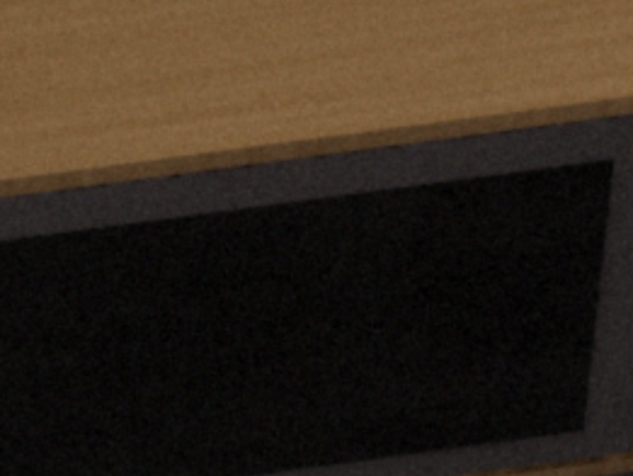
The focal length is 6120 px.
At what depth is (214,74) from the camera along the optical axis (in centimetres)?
138.0

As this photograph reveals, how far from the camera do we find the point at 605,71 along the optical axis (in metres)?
1.379

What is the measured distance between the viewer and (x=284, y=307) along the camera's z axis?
1.480 meters

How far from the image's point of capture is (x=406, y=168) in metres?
1.401

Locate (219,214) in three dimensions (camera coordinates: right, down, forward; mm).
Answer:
(-22, -5, 1412)

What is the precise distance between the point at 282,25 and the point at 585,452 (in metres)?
0.277

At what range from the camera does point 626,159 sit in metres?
1.416

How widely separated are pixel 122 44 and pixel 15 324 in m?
0.108

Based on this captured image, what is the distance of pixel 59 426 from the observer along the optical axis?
154.2 cm

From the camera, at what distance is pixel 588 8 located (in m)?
1.384

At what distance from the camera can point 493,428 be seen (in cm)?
159.5

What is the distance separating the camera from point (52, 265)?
4.688ft

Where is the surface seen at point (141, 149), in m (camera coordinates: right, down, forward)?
(-0.039, -0.020, 1.374)

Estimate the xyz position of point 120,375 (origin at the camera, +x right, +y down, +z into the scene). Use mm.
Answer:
(-48, 34, 1511)
